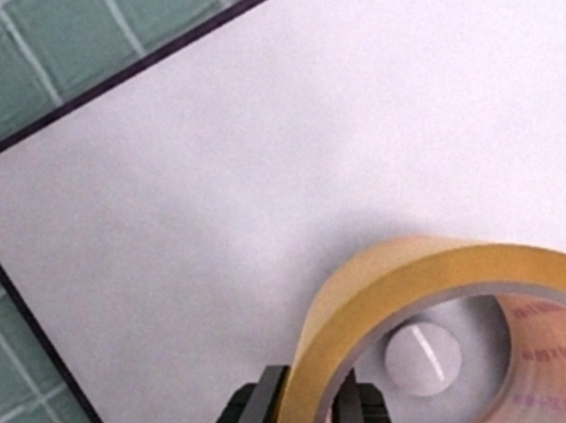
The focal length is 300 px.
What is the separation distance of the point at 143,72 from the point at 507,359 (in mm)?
181

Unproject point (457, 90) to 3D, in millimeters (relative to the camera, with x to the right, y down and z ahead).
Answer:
(68, -44, 112)

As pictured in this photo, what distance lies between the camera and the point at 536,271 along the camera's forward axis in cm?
5.1

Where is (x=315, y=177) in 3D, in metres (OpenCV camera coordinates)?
(0.015, -0.011, 0.119)

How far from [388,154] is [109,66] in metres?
0.116

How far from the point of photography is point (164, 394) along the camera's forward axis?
4.91 inches

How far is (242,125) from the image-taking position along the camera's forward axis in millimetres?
126

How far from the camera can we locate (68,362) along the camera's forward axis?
0.436 ft

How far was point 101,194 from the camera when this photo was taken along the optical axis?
134mm

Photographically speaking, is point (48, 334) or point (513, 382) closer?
point (513, 382)

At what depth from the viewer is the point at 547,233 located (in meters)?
0.101

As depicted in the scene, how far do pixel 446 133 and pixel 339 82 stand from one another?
0.148 feet

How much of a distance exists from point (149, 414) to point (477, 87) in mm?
185

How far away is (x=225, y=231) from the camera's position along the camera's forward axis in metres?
0.124

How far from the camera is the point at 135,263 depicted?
0.427 ft

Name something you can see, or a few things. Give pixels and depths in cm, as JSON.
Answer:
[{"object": "small white round disc", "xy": [420, 356], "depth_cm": 9.6}]
